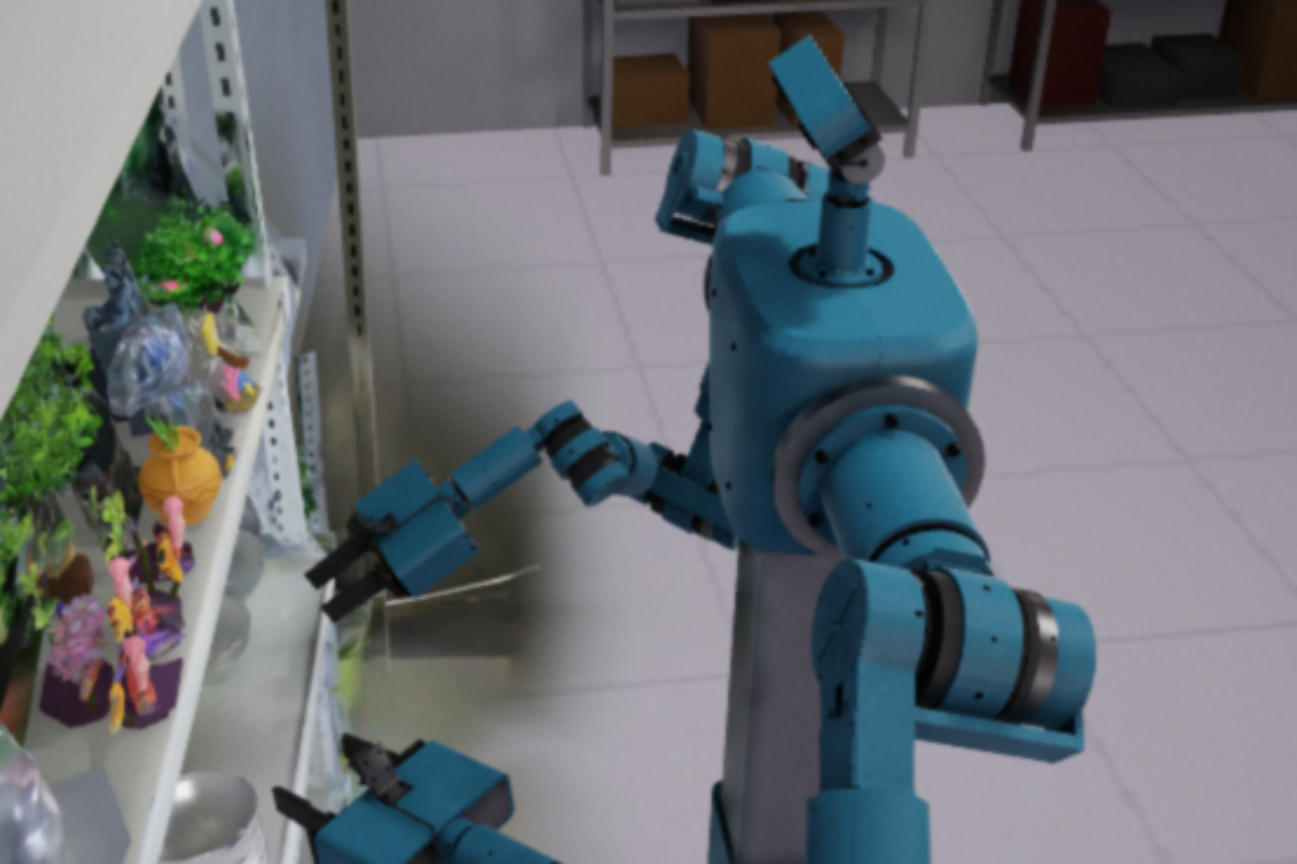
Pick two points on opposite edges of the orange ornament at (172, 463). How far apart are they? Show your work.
True size: about 6.4 cm
Edges: (145, 461), (219, 467)
Size in pixels = sqrt((219 - 145)^2 + (467 - 461)^2) = 74 px
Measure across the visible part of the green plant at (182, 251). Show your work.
True size: about 10.9 cm
Edges: (143, 239), (240, 269)
Size in pixels = sqrt((240 - 143)^2 + (269 - 239)^2) = 102 px
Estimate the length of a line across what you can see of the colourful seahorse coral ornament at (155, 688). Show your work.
True size: about 4.9 cm
Edges: (118, 683), (177, 692)
Size in pixels = sqrt((177 - 118)^2 + (692 - 683)^2) = 60 px
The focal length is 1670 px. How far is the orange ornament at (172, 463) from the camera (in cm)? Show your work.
Distance = focal length * true size / size in pixels = 1670 * 6.4 / 74 = 144.4 cm
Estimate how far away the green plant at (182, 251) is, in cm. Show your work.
Distance = focal length * true size / size in pixels = 1670 * 10.9 / 102 = 178.5 cm
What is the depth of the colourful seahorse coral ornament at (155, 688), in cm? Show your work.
Distance = focal length * true size / size in pixels = 1670 * 4.9 / 60 = 136.4 cm
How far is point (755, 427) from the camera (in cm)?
141.3
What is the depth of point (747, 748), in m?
1.69
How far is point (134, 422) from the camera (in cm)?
160.2
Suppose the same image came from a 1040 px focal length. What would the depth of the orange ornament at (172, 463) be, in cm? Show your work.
Distance = focal length * true size / size in pixels = 1040 * 6.4 / 74 = 89.9 cm
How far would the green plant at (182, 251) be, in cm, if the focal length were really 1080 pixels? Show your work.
Distance = focal length * true size / size in pixels = 1080 * 10.9 / 102 = 115.4 cm
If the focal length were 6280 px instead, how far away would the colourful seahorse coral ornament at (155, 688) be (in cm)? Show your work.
Distance = focal length * true size / size in pixels = 6280 * 4.9 / 60 = 512.9 cm
